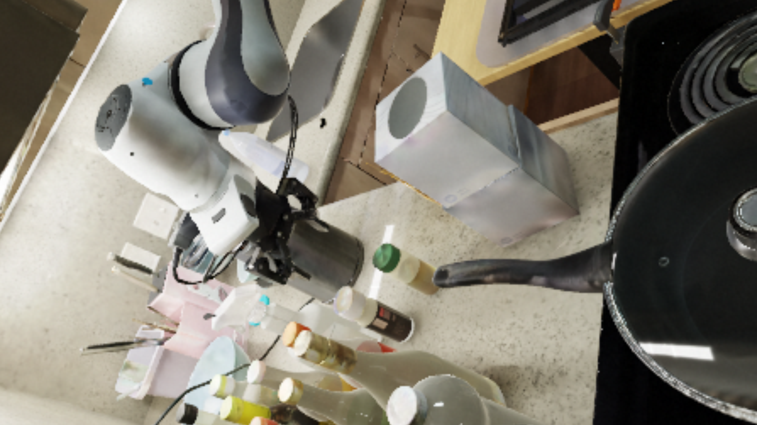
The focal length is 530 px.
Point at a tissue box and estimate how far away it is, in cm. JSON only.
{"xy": [532, 183], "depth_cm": 63.7}
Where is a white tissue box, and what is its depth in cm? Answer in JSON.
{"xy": [415, 137], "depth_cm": 59.2}
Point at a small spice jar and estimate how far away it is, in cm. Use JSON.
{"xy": [380, 322], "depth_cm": 79.4}
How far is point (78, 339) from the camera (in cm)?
152.5
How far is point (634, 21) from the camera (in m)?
0.67
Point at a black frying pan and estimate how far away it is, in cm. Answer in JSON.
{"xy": [539, 273], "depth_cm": 52.6}
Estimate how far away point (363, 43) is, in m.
1.51
